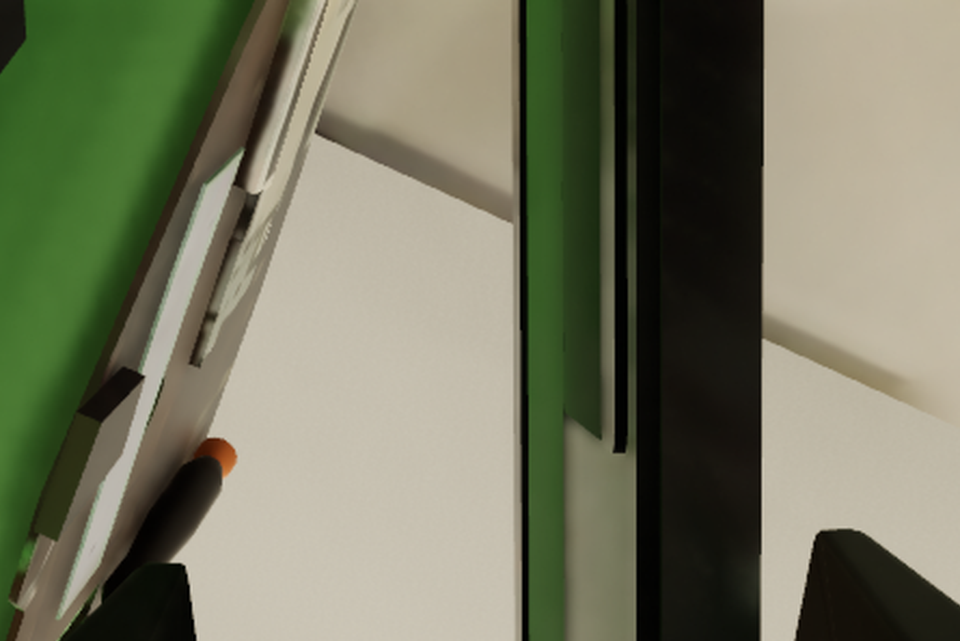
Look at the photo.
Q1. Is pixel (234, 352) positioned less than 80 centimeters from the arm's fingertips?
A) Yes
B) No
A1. A

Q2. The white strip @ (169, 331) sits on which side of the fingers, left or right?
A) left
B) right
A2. A

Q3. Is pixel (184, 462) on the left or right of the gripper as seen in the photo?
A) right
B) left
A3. B

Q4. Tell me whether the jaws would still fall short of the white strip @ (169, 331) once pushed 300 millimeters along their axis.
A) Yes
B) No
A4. B

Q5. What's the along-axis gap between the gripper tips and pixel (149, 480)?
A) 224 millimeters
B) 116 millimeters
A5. A

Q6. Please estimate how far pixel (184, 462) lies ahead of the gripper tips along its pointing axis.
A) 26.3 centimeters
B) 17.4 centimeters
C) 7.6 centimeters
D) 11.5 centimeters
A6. A

